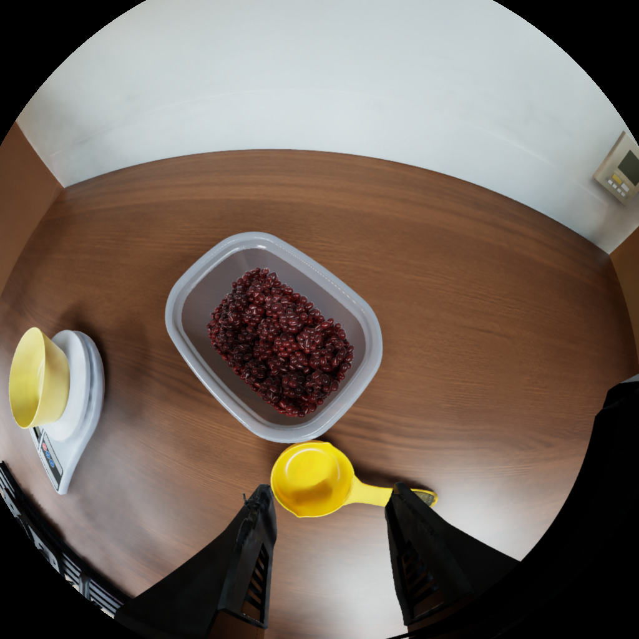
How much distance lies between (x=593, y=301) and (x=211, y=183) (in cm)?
69.8

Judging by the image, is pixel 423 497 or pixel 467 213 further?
pixel 467 213

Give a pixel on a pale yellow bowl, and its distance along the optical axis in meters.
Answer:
(48, 397), 0.138 meters

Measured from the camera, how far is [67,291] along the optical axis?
27.2cm

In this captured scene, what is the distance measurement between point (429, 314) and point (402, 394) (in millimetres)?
90

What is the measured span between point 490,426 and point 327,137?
46.2 centimetres

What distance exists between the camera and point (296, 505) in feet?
0.54

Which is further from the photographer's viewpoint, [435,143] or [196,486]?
[435,143]

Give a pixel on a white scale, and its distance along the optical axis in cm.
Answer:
[85, 354], 19.5 cm

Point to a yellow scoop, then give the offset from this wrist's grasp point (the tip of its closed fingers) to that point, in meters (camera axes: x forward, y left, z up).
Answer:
[311,493], offset (0.094, 0.012, -0.078)

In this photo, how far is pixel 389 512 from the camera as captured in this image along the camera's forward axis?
0.07 metres

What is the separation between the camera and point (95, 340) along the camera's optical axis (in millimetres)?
239

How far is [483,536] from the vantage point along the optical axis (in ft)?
0.50

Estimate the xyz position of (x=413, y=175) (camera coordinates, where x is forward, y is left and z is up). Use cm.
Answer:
(33.9, -15.2, 23.2)

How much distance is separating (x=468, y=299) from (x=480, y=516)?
24.4cm

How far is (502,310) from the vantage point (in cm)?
24.8

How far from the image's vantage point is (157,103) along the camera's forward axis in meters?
0.26

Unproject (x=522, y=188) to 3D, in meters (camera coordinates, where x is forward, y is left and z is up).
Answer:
(0.304, -0.369, 0.238)

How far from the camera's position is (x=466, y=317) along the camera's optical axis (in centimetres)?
24.6

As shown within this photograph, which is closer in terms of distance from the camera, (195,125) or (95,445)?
(95,445)
